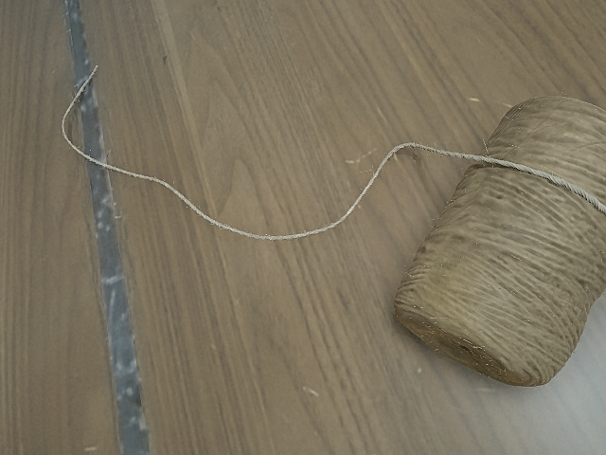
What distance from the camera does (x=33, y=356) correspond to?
34.0 cm

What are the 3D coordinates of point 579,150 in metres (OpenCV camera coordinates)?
(0.104, -0.029, 0.209)

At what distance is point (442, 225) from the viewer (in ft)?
0.74

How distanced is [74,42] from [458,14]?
1.028 ft

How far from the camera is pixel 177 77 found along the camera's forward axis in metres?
0.39

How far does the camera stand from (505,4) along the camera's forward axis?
12.76 inches

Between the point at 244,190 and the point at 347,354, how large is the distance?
0.399 feet

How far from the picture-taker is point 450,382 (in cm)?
25.5

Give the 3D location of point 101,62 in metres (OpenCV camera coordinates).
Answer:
(-0.162, -0.133, 0.429)

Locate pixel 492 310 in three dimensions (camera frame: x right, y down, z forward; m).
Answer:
(0.068, 0.030, 0.197)

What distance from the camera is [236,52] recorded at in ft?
1.26

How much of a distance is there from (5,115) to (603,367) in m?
0.46

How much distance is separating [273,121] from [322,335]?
143 mm

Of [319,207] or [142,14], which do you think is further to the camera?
[142,14]

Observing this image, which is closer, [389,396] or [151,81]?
[389,396]

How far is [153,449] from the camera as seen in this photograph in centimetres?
28.9

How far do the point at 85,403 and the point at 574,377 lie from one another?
0.26m

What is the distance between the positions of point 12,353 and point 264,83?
243 mm

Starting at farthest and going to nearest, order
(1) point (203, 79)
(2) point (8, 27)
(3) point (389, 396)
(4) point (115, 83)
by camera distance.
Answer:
(2) point (8, 27), (4) point (115, 83), (1) point (203, 79), (3) point (389, 396)

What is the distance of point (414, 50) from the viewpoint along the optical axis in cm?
33.3

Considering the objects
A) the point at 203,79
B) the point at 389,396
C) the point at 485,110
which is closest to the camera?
the point at 389,396

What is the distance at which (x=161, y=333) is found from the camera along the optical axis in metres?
0.32

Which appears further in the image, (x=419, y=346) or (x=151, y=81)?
(x=151, y=81)
